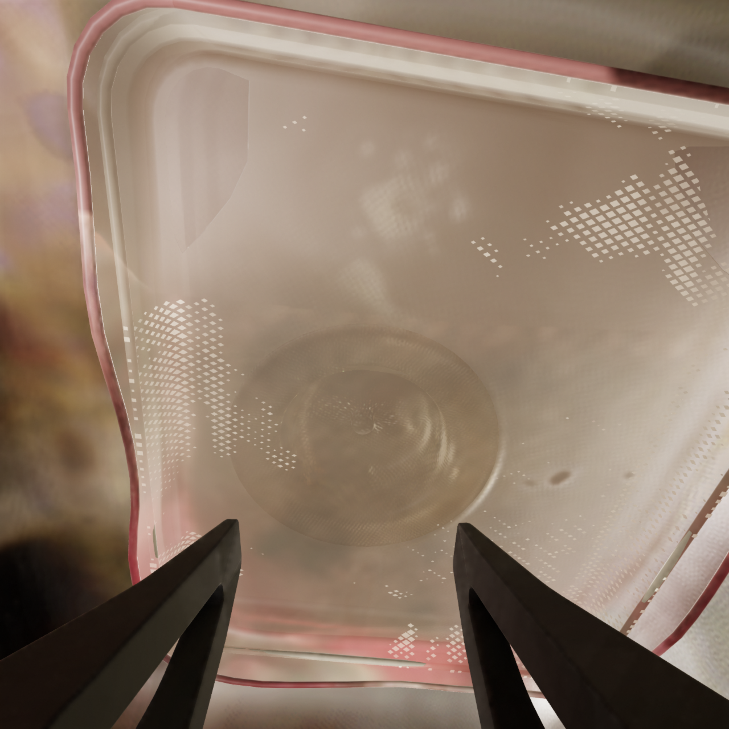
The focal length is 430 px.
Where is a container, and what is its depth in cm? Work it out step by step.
Pixel: (363, 659)
Endpoints: (252, 650), (424, 665)
Size in the image = sqrt((424 - 252)^2 + (665 - 650)^2) = 173 px
Actual size ≈ 8.9 cm
Distance from the camera = focal length * actual size / size in the image = 430 * 8.9 / 173 = 22.1 cm
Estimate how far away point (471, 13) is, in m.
0.123
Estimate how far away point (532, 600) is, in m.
0.070
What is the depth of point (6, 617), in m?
0.218
